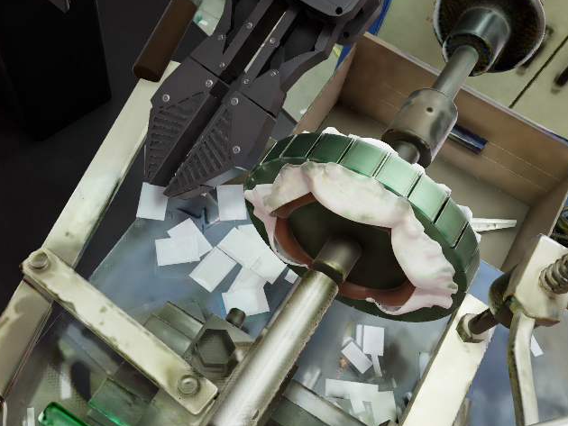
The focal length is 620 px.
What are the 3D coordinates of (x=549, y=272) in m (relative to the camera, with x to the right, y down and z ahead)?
(0.113, 0.026, 0.269)

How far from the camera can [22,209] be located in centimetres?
90.4

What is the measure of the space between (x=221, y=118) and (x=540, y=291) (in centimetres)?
19.5

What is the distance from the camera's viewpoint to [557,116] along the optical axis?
3.577ft

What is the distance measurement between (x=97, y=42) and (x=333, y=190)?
77.2 cm

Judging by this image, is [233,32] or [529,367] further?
[233,32]

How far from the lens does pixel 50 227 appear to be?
897mm

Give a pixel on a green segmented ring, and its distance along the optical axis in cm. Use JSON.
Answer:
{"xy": [353, 173], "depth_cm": 21.4}

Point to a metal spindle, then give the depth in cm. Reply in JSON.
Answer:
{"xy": [314, 290], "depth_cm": 23.2}

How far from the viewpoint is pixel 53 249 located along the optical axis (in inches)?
13.70

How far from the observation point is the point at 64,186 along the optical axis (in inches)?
36.66

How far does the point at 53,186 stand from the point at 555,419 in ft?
2.774

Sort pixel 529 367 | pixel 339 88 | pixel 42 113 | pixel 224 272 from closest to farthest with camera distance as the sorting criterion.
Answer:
pixel 529 367 → pixel 224 272 → pixel 339 88 → pixel 42 113

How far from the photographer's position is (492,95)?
112.9cm

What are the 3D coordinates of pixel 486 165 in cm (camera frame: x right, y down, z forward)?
(19.2, -4.4, 60.5)

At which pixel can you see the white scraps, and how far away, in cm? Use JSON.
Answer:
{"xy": [380, 401], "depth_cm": 37.2}

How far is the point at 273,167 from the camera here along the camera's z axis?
23.8 centimetres

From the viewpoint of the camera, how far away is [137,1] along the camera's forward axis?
1.118m

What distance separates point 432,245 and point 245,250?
0.660ft
